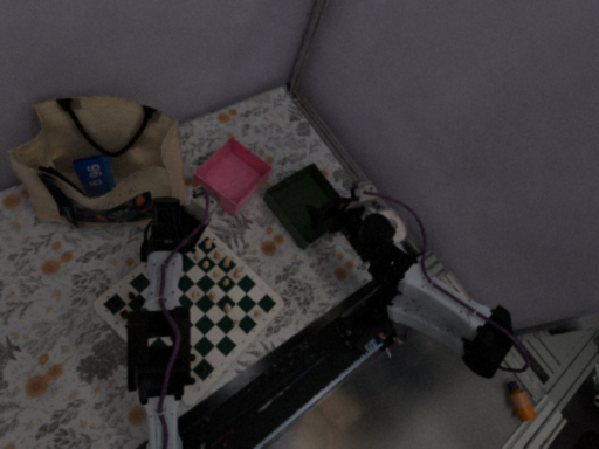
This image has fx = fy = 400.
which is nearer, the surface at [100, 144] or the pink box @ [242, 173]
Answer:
the surface at [100, 144]
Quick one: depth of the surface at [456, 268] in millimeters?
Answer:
1247 mm
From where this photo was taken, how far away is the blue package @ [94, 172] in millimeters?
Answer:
969 mm
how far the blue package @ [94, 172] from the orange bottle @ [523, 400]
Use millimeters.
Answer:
1264 mm
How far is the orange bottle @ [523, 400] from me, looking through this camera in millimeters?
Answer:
1085 mm
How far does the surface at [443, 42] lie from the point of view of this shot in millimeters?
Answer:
932 mm
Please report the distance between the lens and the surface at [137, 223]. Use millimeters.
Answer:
1041 mm
